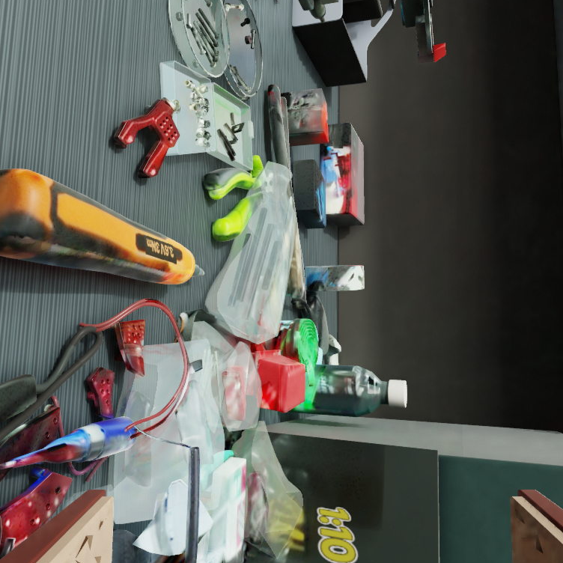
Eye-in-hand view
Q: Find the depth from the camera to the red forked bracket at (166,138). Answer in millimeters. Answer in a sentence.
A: The estimated depth of the red forked bracket at (166,138) from the camera is 312 mm.
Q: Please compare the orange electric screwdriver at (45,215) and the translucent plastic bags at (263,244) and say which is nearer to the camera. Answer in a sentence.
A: In the comparison between the orange electric screwdriver at (45,215) and the translucent plastic bags at (263,244), the closer to the camera is the orange electric screwdriver.
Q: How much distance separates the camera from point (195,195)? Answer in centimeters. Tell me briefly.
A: The camera is separated from point (195,195) by 37.4 cm.
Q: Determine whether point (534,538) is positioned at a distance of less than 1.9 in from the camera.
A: no
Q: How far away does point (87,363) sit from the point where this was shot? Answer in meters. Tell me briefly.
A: Point (87,363) appears at a camera distance of 0.269 m.
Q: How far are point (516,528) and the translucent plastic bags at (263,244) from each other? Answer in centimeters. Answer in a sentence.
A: The distance separating point (516,528) and the translucent plastic bags at (263,244) is roughly 33.7 cm.
